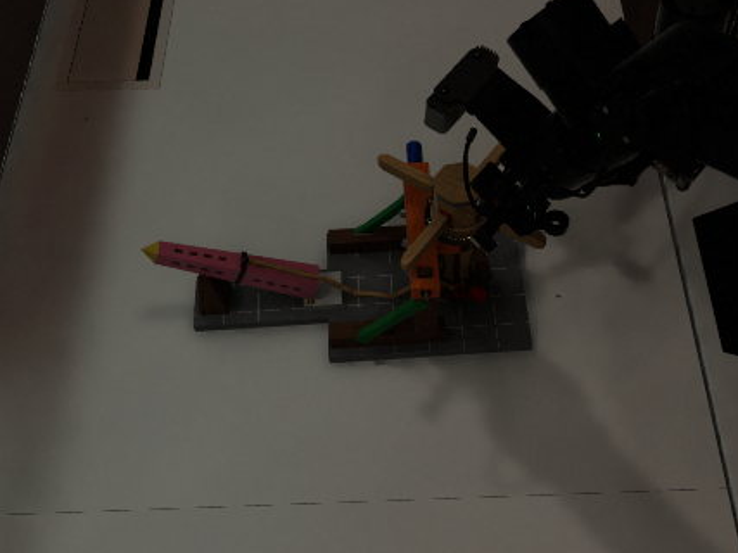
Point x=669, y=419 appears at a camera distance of 86.6 centimetres.
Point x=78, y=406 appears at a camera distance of 90.9 centimetres.
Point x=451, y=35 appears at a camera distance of 116.4 centimetres.
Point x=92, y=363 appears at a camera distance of 93.4 centimetres.
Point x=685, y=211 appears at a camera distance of 100.3 centimetres.
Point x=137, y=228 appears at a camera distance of 102.2 centimetres.
